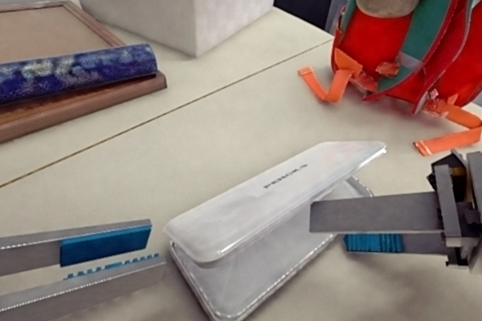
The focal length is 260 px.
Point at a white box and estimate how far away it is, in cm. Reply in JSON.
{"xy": [254, 239], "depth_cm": 15.6}
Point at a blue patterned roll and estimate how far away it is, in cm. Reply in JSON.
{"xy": [83, 67], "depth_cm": 28.1}
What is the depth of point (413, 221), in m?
0.147
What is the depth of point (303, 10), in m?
0.943
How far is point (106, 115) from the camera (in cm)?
31.0
